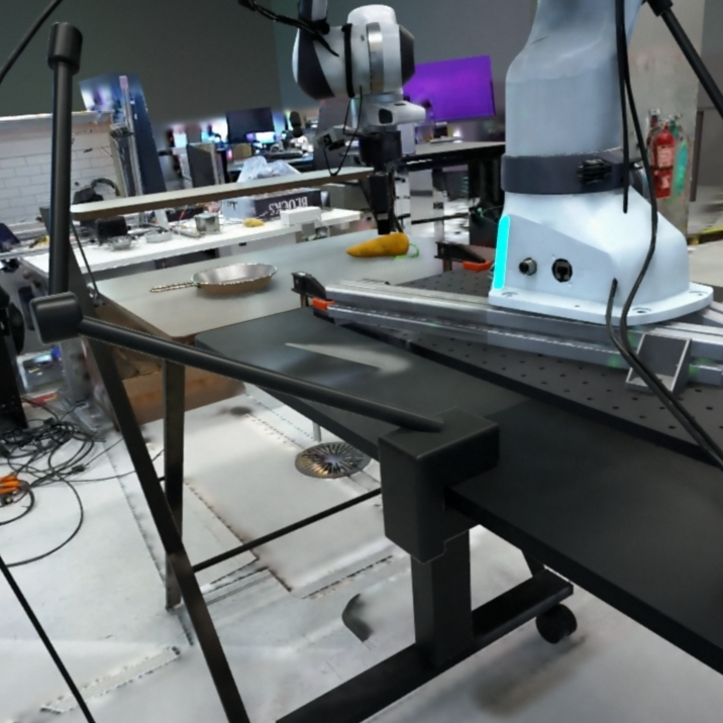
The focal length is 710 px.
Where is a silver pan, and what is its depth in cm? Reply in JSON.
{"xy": [208, 280], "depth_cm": 116.3}
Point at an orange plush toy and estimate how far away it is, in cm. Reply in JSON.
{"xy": [396, 243], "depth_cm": 125.8}
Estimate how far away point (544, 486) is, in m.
0.502
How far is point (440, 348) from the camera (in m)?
0.747
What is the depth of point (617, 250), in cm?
63.3
